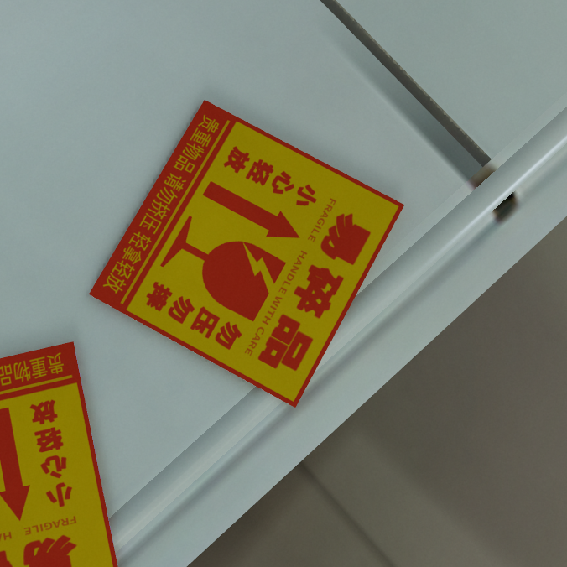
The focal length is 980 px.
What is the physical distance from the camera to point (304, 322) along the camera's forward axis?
20.2cm

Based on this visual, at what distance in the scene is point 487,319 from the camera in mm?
956

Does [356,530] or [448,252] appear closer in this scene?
[448,252]

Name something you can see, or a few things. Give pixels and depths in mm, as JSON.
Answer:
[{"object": "yellow warning sticker", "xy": [214, 220], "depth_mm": 206}]

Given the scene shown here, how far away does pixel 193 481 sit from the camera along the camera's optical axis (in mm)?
197

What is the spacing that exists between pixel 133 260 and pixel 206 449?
4.2cm

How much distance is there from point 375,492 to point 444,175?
0.748 metres

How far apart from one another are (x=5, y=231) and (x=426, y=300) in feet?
0.296

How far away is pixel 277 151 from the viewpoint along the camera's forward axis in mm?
209

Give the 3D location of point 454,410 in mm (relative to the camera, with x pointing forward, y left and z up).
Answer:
(939, -164, -122)

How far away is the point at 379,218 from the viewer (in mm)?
207

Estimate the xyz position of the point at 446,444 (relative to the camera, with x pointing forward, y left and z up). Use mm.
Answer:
(932, -155, -154)

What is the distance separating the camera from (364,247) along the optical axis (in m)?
0.205

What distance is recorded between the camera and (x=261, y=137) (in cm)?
21.0

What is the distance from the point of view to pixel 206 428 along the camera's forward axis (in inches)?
7.85

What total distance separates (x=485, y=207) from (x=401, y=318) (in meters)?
0.030

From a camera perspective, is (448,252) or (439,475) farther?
(439,475)
